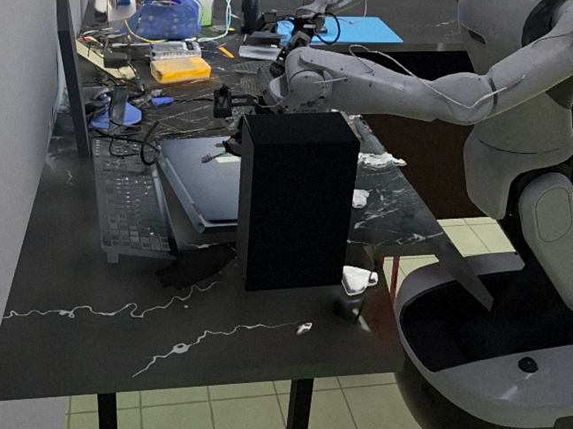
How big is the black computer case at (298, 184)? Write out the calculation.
Actual size ≈ 31.9 cm
Edges: (293, 288), (302, 113)
Size in the image = √((302 - 293)² + (288 - 113)²) = 175 px
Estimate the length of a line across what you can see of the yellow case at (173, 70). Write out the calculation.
Actual size ≈ 18.6 cm
Edges: (151, 72), (210, 67)
Size in the image = √((210 - 151)² + (72 - 67)²) = 59 px
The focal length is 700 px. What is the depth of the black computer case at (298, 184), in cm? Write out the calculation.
Depth = focal length · actual size / size in the image = 700 · 31.9 / 175 = 127.6 cm
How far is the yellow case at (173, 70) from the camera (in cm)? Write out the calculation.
Depth = focal length · actual size / size in the image = 700 · 18.6 / 59 = 220.7 cm
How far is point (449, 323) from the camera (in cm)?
211.1
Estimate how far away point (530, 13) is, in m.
1.415
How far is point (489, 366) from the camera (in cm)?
177.8
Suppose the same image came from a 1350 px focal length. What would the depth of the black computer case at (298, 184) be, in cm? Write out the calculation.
Depth = focal length · actual size / size in the image = 1350 · 31.9 / 175 = 246.1 cm
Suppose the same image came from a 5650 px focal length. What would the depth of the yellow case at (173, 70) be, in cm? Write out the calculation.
Depth = focal length · actual size / size in the image = 5650 · 18.6 / 59 = 1781.2 cm
